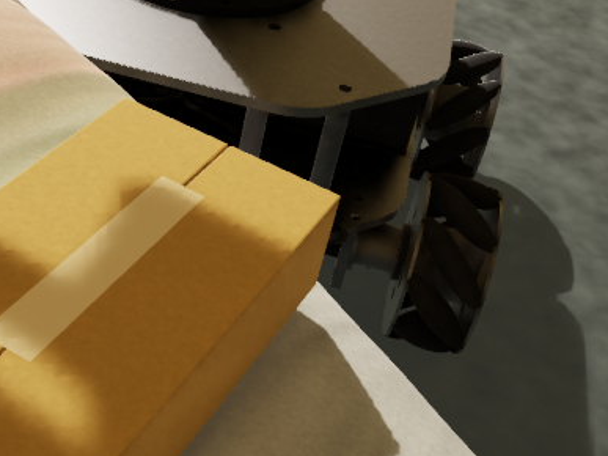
Q: Point 428,109 closer than point 192,337?
A: no
Q: What's the distance between point 38,406 and point 121,79? (Unit: centimeters) A rough figure will do.
A: Around 83cm.
Q: I need the actual distance from point 428,109 to point 398,266, not the on-screen one. (Unit: centimeters) A rough figure will do.
A: It comes to 26cm.
